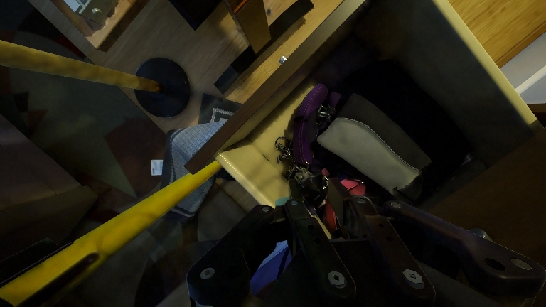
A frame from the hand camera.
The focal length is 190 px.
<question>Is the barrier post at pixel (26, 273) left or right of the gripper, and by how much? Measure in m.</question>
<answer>left: 0.361 m</answer>
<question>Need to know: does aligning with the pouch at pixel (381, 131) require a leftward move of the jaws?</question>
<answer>no</answer>
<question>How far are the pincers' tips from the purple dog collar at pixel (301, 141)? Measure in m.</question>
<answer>0.180 m</answer>
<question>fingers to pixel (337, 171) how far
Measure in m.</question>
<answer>0.213 m</answer>
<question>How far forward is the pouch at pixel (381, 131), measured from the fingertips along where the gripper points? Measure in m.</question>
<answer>0.160 m</answer>
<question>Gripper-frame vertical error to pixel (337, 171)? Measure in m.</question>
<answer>down: 0.054 m</answer>
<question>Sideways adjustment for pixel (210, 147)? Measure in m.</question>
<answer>left: 0.106 m</answer>
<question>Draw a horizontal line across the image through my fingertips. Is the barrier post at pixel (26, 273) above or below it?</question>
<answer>below</answer>
